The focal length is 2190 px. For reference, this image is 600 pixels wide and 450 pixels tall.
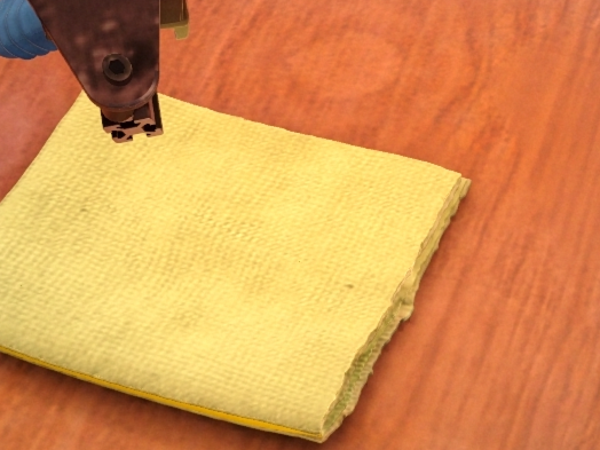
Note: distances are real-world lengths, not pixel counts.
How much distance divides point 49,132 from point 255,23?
75mm

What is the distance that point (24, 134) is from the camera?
23.68 inches

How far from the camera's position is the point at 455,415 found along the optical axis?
525 millimetres

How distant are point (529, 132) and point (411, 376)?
3.91 inches

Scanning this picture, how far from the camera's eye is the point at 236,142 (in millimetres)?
588

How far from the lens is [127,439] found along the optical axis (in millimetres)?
519

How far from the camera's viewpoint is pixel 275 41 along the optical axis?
2.076 feet

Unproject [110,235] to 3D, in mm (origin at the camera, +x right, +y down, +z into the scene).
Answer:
(-49, 3, 561)

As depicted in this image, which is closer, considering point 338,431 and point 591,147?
point 338,431

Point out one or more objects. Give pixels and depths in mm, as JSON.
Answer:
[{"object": "cloth", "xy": [83, 277], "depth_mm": 549}]

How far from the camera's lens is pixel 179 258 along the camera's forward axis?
55.4 cm

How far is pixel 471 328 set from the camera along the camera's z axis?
54.7 cm

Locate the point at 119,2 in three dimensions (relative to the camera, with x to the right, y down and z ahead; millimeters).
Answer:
(-31, -38, 373)

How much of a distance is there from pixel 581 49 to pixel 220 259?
13.9cm

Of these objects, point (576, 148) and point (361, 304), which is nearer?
point (361, 304)

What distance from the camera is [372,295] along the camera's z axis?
545 mm

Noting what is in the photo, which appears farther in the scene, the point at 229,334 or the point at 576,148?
the point at 576,148

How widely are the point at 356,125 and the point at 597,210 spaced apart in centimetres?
7.2
